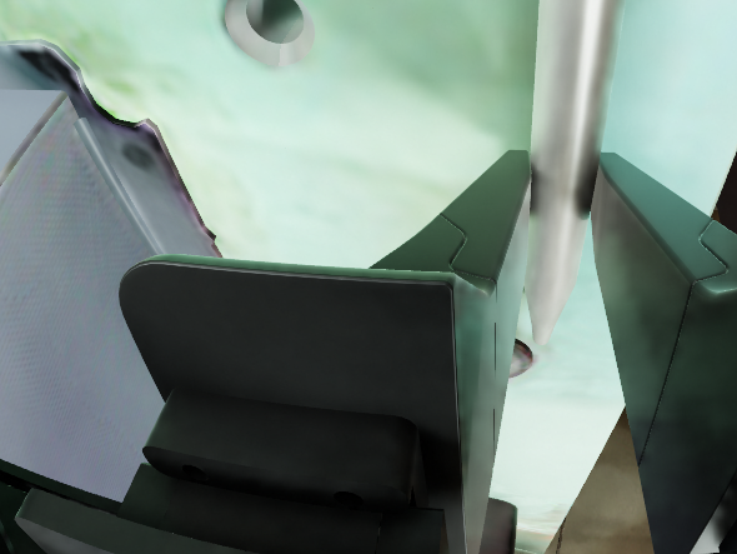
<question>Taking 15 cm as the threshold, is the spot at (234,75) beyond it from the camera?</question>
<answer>No</answer>
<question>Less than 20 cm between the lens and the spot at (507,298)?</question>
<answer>Yes</answer>
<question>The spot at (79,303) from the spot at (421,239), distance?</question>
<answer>11.8 cm</answer>
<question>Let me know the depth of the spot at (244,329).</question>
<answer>4.8 cm</answer>
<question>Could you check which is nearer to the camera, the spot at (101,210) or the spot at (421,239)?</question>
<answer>The spot at (421,239)</answer>
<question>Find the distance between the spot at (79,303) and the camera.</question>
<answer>15.3 cm</answer>
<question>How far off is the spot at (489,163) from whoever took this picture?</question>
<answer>12.1 cm</answer>
